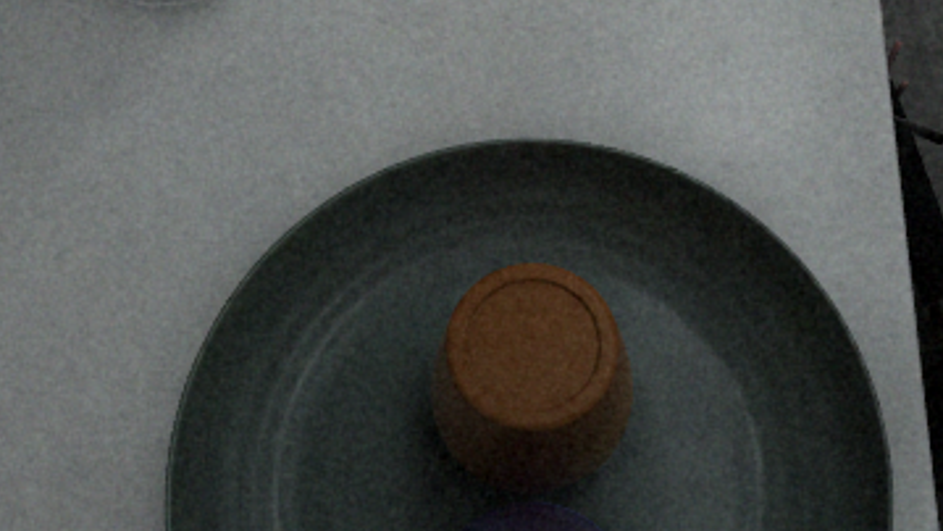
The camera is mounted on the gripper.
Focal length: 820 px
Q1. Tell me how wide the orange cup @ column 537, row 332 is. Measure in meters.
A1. 0.07m.

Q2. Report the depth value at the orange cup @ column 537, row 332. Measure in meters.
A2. 0.24m.

